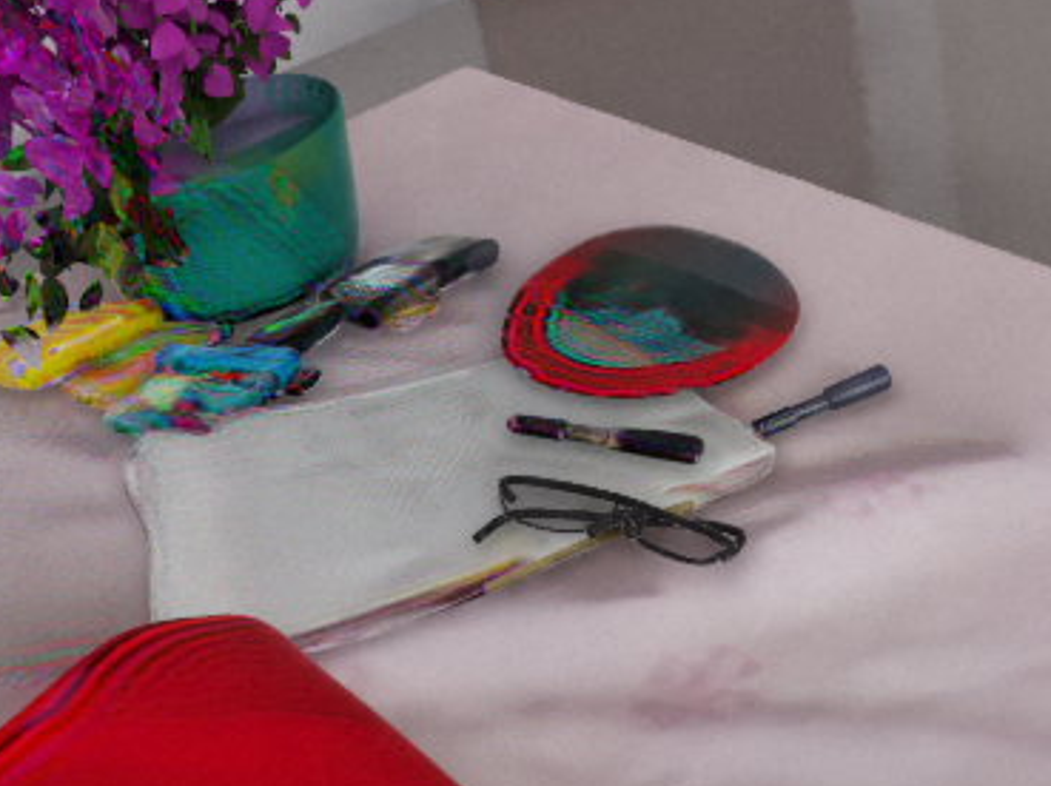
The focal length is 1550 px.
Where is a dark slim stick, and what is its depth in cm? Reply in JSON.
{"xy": [867, 377], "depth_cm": 79.8}
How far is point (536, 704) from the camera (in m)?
0.650
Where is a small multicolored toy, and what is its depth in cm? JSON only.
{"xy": [175, 400], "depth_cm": 88.7}
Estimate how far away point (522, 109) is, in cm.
121.3
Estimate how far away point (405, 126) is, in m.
1.220
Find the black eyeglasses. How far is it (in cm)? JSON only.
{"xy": [682, 539], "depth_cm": 70.5}
